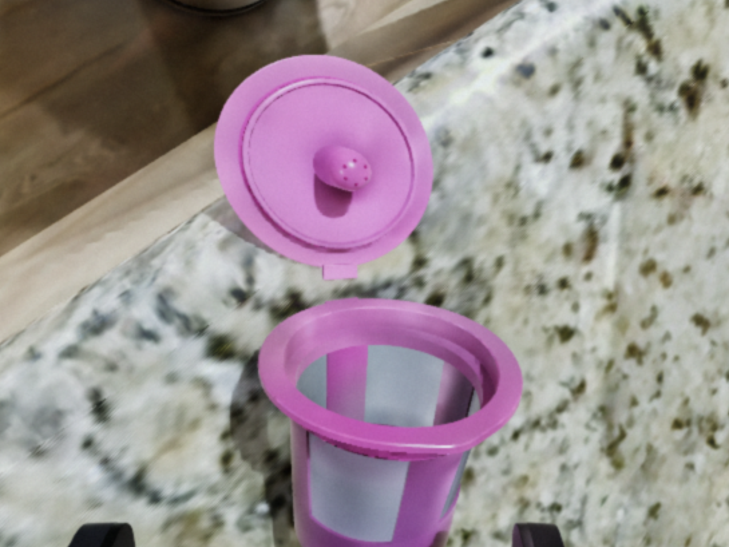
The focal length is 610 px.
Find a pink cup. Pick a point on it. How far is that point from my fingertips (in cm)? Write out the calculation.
Where the fingertips would meet: pixel (323, 537), depth ≈ 11.1 cm
Pink cup: pixel (348, 369), depth ≈ 14.5 cm
Ahead = object depth - fingertip depth = 14.5 - 11.1 = 3.4 cm
Right of the fingertips ≈ 0.3 cm
Down from the fingertips ≈ -2.3 cm
Straight-line distance = √(ahead² + right² + down²) = √(3.4² + 0.3² + (-2.3)²) = 4.1 cm
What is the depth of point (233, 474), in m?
0.143
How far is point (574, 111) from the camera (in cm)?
16.6
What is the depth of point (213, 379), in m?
0.138
